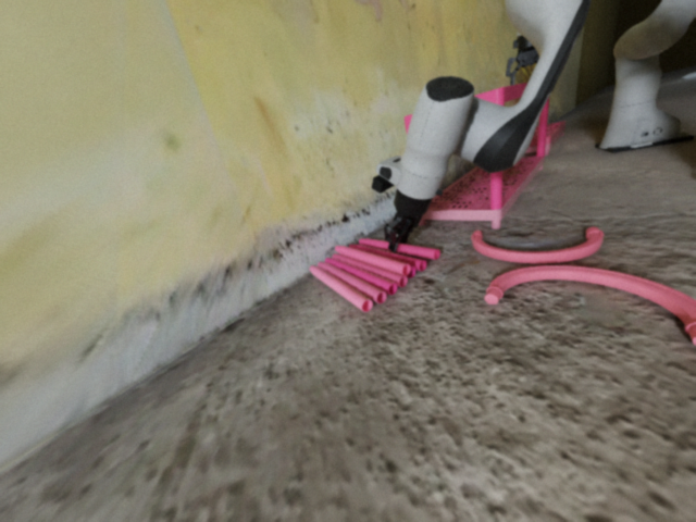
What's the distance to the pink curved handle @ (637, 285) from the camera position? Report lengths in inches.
That's 13.3 in.
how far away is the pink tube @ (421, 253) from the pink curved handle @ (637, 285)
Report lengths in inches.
About 12.9 in, straight-line.
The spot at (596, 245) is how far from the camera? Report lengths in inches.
It's roughly 17.3 in from the lens.
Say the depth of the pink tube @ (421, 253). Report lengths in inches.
About 22.6 in from the camera.
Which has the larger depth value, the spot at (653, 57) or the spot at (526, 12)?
The spot at (653, 57) is further away.
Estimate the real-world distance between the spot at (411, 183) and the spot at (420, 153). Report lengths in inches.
Approximately 2.1 in.
